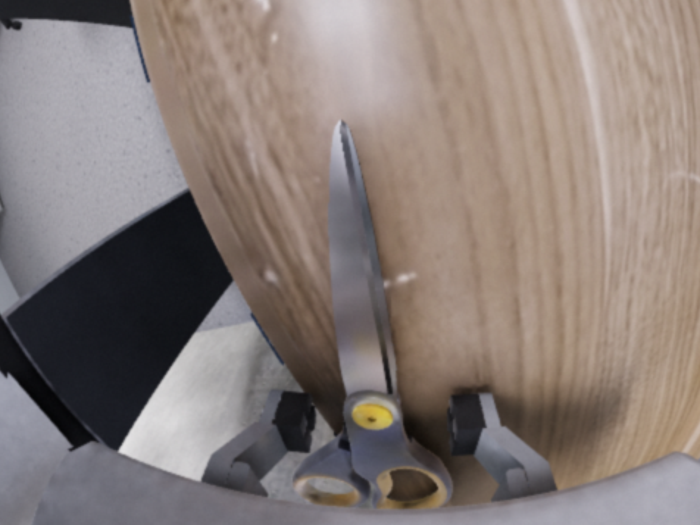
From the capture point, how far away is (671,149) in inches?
2.55

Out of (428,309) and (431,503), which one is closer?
(428,309)

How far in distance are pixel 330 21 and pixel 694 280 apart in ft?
0.509

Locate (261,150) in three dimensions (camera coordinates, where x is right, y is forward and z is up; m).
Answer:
(-0.024, 0.083, 0.028)

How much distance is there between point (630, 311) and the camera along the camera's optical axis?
92 mm

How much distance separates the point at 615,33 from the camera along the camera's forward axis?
54mm

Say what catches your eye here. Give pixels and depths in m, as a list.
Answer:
- scissors (368, 458): 0.125 m

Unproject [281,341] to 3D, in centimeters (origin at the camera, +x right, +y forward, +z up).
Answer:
(-2.4, 11.3, -2.7)

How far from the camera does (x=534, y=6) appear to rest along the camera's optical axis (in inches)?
2.22

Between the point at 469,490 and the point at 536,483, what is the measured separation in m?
0.113

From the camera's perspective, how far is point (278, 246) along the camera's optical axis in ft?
0.314

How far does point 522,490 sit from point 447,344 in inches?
2.07

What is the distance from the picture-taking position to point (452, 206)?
84 mm

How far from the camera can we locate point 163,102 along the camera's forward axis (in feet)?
0.261

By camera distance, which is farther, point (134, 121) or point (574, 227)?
point (134, 121)

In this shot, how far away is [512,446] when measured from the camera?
85 mm

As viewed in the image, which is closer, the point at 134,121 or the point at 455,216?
the point at 455,216

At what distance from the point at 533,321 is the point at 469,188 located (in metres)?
0.051
